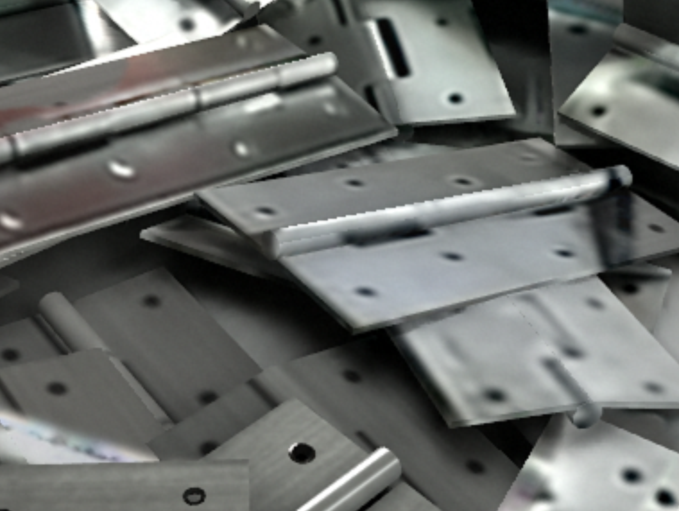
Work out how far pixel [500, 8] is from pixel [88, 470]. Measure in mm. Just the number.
275
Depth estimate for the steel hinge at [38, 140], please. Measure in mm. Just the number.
353
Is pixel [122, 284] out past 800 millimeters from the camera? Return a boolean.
False
